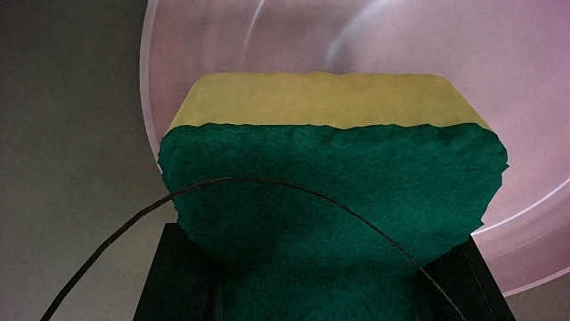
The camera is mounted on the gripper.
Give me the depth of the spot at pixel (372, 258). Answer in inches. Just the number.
4.1
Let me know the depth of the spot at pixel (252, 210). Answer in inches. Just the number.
3.5
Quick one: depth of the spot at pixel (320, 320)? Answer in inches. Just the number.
4.6
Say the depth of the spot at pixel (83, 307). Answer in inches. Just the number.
9.4
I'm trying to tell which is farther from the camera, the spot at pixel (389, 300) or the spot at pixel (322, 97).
spot at pixel (389, 300)
